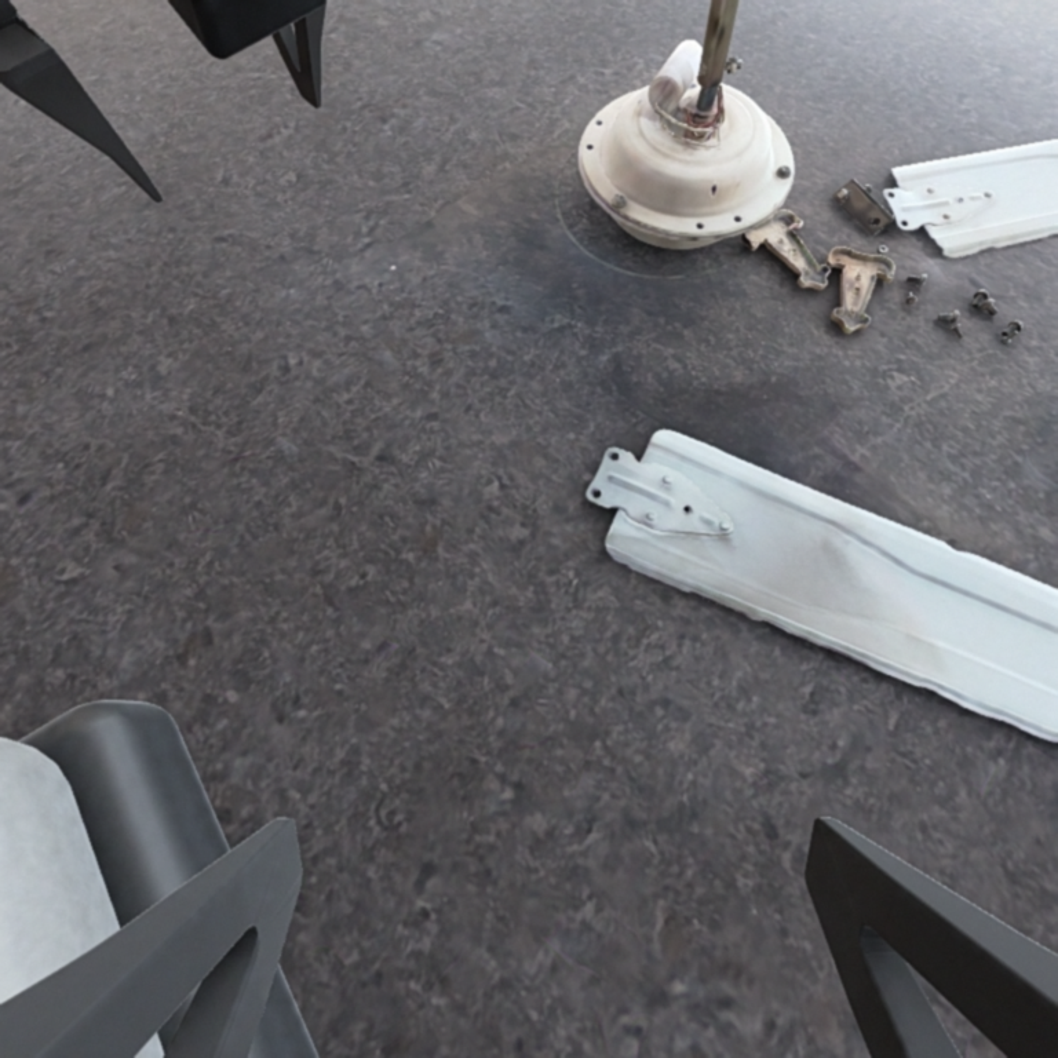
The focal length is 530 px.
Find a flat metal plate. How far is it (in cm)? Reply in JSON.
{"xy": [856, 197], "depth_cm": 51.3}
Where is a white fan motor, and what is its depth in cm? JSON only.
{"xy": [697, 159], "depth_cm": 43.4}
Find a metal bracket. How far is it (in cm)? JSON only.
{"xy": [853, 269], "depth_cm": 48.6}
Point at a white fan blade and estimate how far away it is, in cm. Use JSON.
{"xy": [1022, 179], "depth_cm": 52.4}
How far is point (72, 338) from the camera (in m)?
0.47
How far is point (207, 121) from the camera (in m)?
0.57
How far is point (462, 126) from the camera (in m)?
0.56
